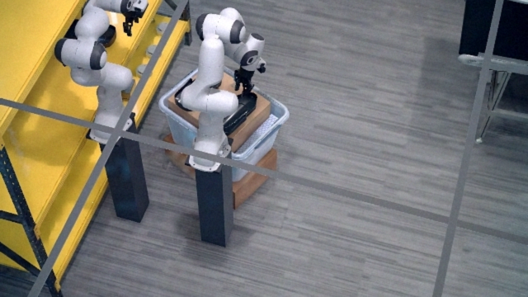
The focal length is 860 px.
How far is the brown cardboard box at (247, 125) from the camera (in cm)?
461.5
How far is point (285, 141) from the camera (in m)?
5.12
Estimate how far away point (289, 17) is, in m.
5.71
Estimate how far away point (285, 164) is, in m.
5.03
